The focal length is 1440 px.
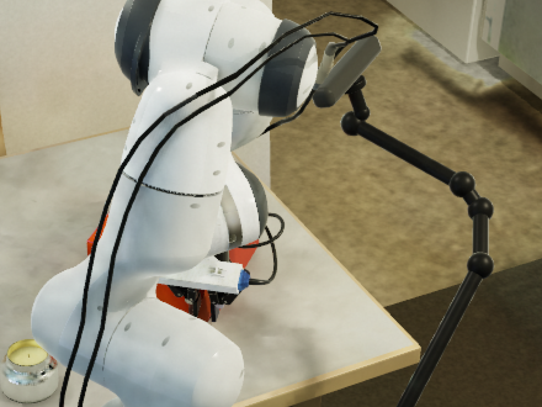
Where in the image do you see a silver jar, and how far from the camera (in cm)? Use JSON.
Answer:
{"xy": [35, 380], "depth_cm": 199.7}

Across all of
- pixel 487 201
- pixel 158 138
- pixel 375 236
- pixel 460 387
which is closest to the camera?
pixel 158 138

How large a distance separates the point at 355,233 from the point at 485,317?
440 millimetres

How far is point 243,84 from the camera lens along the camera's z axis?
1430 mm

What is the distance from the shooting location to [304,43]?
58.90 inches

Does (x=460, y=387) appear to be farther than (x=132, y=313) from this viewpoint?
Yes

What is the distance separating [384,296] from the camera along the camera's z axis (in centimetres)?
349.3

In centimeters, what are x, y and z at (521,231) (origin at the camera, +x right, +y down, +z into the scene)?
(65.0, 7.2, 374.9)

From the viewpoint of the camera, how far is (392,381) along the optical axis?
3.23 meters

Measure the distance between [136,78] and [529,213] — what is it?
245.9cm

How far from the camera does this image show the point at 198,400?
1472mm

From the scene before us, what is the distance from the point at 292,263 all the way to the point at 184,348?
0.85 meters

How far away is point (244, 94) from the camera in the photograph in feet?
4.92

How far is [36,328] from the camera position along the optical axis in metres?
1.56

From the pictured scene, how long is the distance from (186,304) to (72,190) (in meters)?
0.39

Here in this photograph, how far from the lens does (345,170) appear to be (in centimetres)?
394.7

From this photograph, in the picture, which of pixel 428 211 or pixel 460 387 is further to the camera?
pixel 428 211

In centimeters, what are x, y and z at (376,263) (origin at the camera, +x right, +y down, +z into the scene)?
(26.3, 14.9, 360.3)
